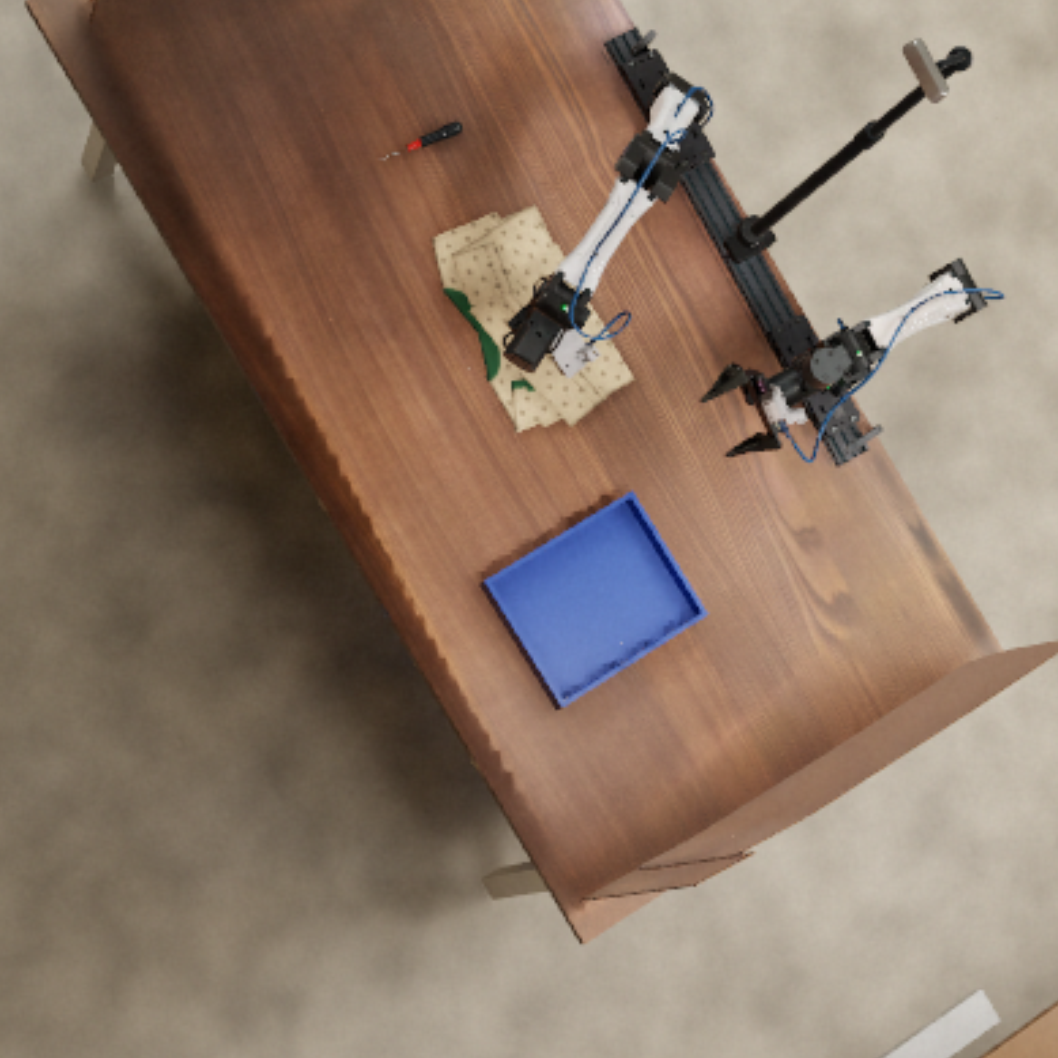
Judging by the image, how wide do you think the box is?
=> 0.29 m.
